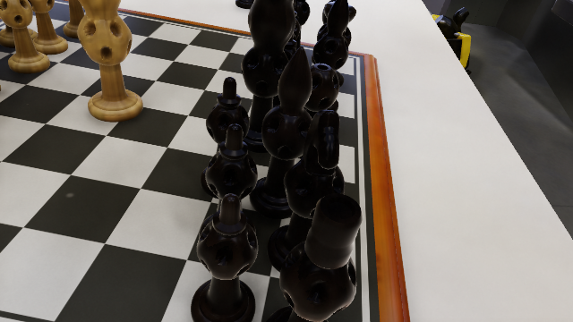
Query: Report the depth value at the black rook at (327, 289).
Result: roughly 0.120m
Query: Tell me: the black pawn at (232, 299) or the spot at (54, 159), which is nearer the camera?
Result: the black pawn at (232, 299)
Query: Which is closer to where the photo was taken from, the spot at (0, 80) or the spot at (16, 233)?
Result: the spot at (16, 233)
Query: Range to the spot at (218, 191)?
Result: roughly 0.164m
